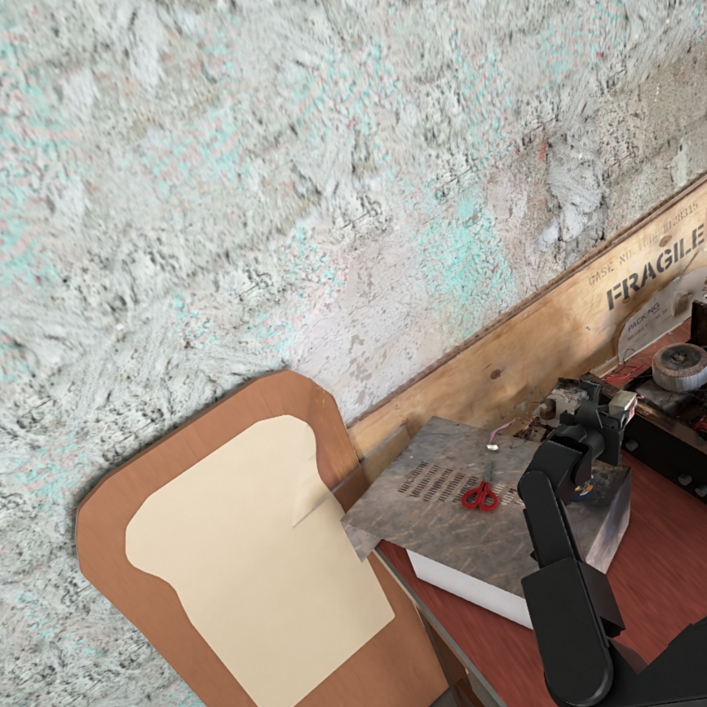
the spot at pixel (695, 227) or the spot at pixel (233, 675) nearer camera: the spot at pixel (233, 675)
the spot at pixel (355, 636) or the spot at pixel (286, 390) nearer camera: the spot at pixel (286, 390)
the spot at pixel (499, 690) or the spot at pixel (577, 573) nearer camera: the spot at pixel (577, 573)
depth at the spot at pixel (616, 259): 5.2 ft
